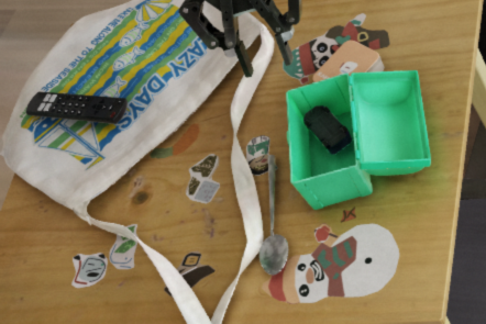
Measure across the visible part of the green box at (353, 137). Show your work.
True size: about 15.4 cm
Edge pixels: (289, 147), (426, 127)
Apparent size = sqrt((426 - 289)^2 + (147 - 127)^2) = 138 px
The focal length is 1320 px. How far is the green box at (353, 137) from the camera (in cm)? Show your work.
Depth = focal length * true size / apparent size = 1320 * 15.4 / 138 = 147.3 cm
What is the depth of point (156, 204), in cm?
156.0
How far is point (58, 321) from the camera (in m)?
1.494
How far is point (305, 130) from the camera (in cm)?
153.5
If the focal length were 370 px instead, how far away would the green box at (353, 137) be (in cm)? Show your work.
Depth = focal length * true size / apparent size = 370 * 15.4 / 138 = 41.3 cm
